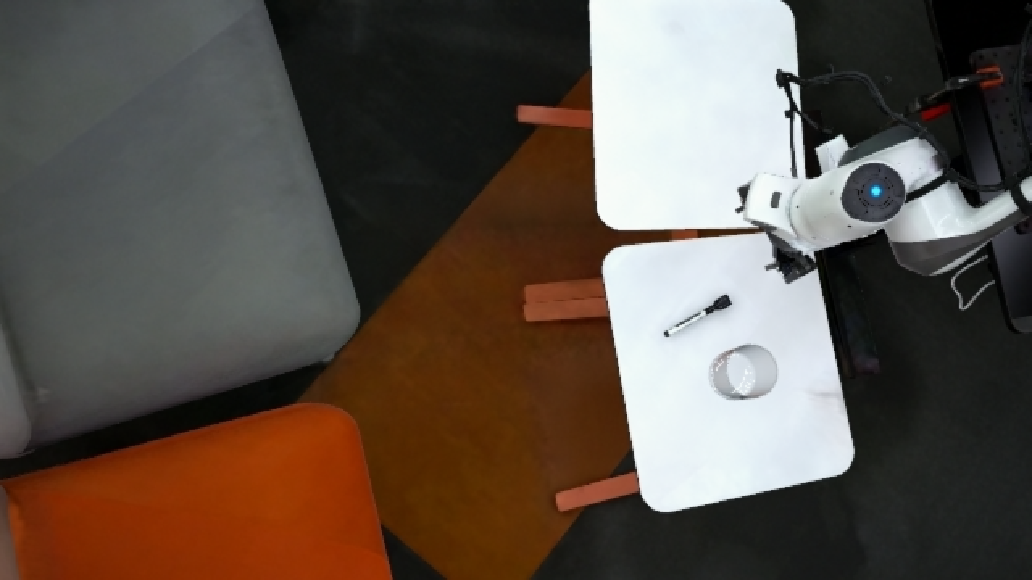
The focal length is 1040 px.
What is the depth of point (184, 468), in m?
1.65
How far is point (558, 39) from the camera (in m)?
2.36
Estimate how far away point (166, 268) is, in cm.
170.2
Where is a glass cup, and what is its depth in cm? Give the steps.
Position in the image: (736, 372)
Endpoints: (709, 371), (776, 371)
Span in pixels = 776 - 709 = 67 px
Physical span ≈ 10.2 cm
Depth = focal length * physical span / span in pixels = 1040 * 10.2 / 67 = 158.3 cm
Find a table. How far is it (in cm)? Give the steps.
Position in the image: (803, 434)
Endpoints: (664, 241), (709, 504)
Span in pixels = sqrt((709 - 664)^2 + (504 - 241)^2) = 267 px
Physical span ≈ 41.7 cm
Depth = focal length * physical span / span in pixels = 1040 * 41.7 / 267 = 162.4 cm
